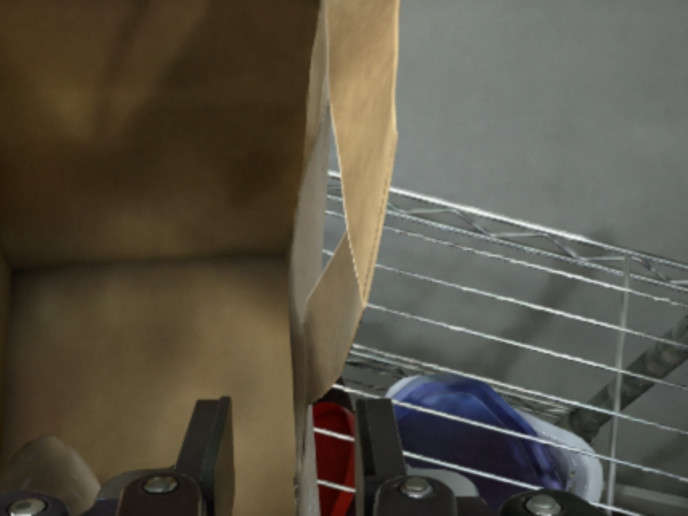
viewer distance to point (314, 266) = 228 mm.
dist point (642, 386) to point (166, 260) = 424 mm.
depth to point (422, 344) = 1136 mm.
distant one of point (166, 260), point (511, 371) = Point (511, 371).
point (66, 395) z-depth = 520 mm.
depth order point (358, 263) vs point (642, 386) - farther = Point (642, 386).
